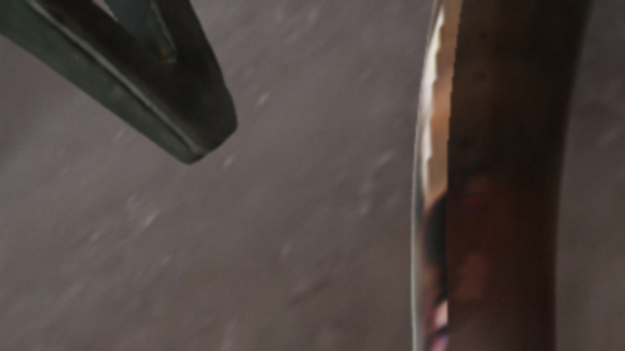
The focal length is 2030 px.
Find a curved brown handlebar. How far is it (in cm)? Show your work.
Pixel: (479, 219)
Endpoints: (411, 278), (557, 281)
Size in the image = √((557 − 411)² + (281 − 278)²) = 146 px
Physical size ≈ 2.2 cm
Depth = focal length × physical size ÷ size in the image = 2030 × 2.2 ÷ 146 = 30.6 cm
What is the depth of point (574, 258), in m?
0.360
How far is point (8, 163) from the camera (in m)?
0.550
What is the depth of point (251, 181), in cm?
45.2
